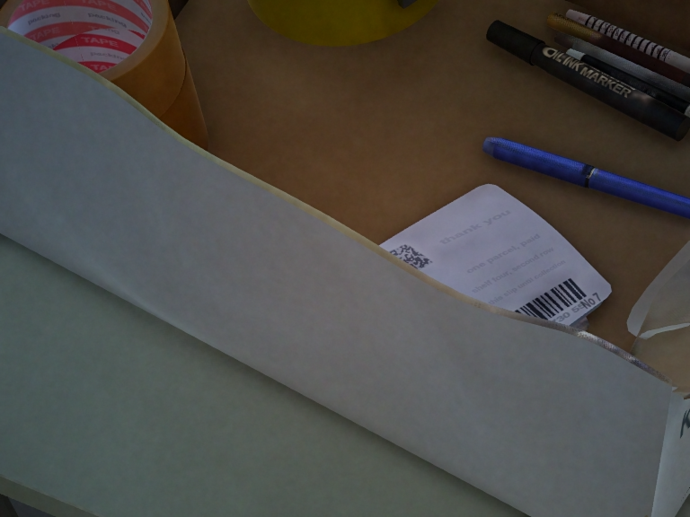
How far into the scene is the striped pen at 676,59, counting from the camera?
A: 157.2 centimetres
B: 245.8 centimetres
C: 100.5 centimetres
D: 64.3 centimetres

C

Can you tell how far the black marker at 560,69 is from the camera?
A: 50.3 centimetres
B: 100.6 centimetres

B

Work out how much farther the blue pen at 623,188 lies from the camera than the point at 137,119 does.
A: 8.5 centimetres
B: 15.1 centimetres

B

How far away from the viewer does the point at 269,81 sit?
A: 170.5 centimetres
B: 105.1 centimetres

B

